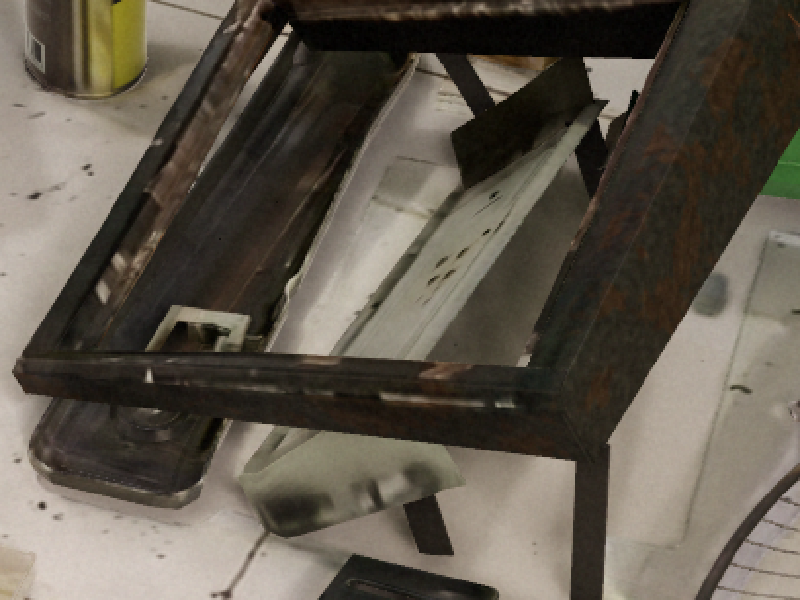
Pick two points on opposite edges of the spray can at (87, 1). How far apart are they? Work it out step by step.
True size ≈ 5.9 cm
Edge pixels: (25, 1), (146, 1)
Apparent size = 146 − 25 = 121 px
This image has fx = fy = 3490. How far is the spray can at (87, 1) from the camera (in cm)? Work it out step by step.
Distance = focal length × true size ÷ apparent size = 3490 × 5.9 ÷ 121 = 170.2 cm
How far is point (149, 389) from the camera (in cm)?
146.9
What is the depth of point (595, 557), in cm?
141.7
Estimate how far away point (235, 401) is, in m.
1.446
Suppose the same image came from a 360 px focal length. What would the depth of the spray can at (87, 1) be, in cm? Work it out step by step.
Distance = focal length × true size ÷ apparent size = 360 × 5.9 ÷ 121 = 17.6 cm
